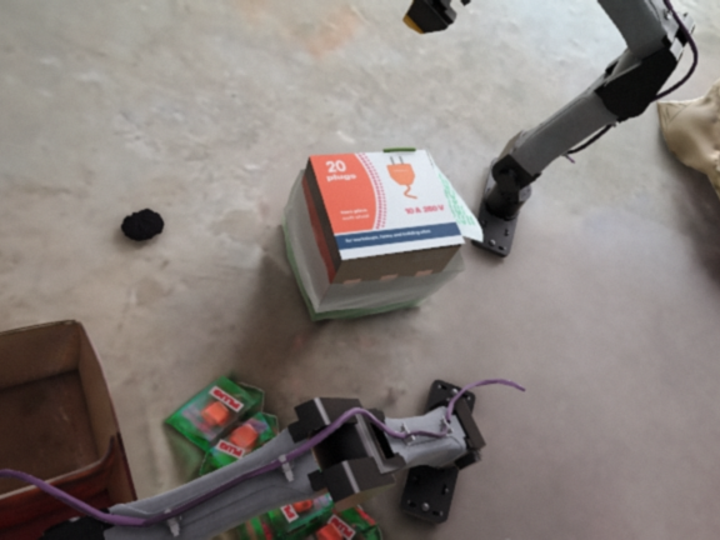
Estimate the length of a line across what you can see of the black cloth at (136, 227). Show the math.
Physical span ≈ 5.8 cm
Opposite edges: (122, 232), (162, 219)
Span in the image = sqrt((162 - 122)^2 + (232 - 219)^2) = 42 px
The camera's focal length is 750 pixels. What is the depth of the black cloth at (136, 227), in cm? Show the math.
Distance = focal length * physical span / span in the image = 750 * 5.8 / 42 = 103.6 cm
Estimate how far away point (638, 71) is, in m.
0.961
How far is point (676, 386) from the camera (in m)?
1.280
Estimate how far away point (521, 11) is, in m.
1.620
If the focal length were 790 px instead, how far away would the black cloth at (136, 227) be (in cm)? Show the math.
Distance = focal length * physical span / span in the image = 790 * 5.8 / 42 = 109.1 cm
